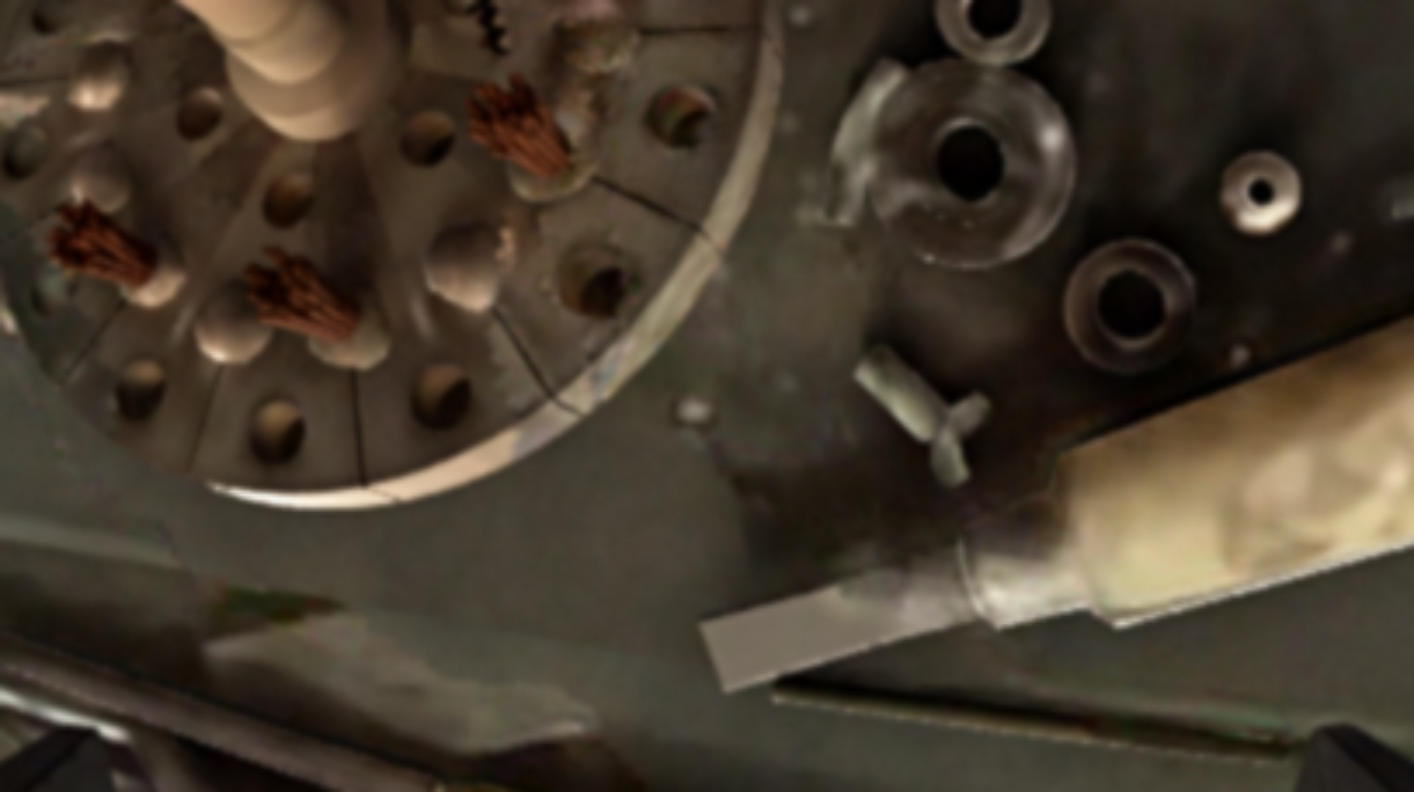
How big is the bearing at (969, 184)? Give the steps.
True size ≈ 3.0 cm
Endpoints: (969, 59), (969, 266)
Size in pixels = 266 - 59 = 207 px
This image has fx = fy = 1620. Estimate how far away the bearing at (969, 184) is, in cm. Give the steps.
Distance = focal length × true size / size in pixels = 1620 × 3.0 / 207 = 23.5 cm
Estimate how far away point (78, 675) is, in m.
0.310
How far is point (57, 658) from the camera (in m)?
0.313
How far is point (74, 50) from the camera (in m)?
0.253
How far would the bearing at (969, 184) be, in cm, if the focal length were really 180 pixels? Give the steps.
Distance = focal length × true size / size in pixels = 180 × 3.0 / 207 = 2.6 cm
